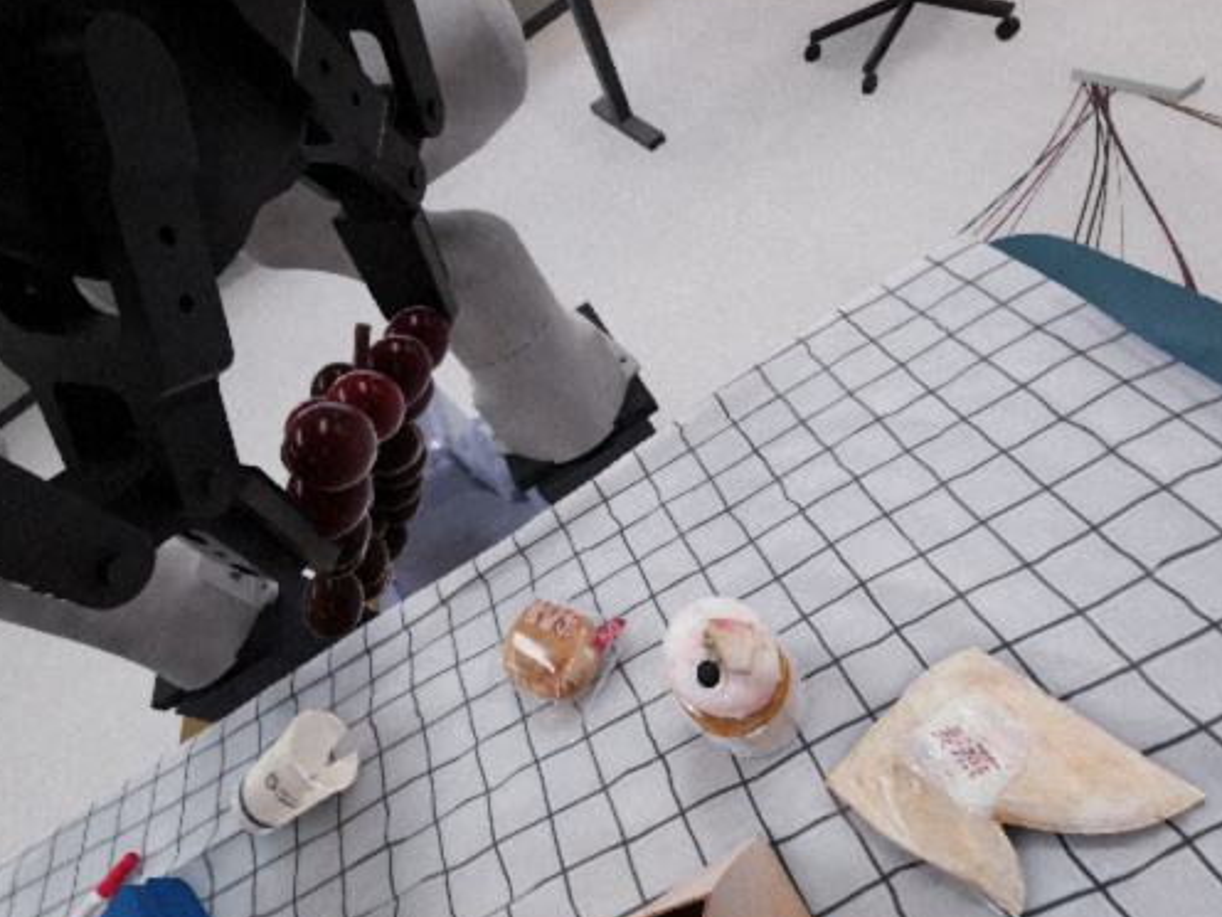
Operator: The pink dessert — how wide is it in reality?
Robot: 6.8 centimeters.
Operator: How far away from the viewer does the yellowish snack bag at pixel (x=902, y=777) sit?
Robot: 34.0 centimeters.
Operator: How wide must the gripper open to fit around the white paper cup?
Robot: 5.9 centimeters.
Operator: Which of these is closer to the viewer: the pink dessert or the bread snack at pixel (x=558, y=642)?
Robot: The pink dessert.
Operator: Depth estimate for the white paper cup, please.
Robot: 55.1 centimeters.
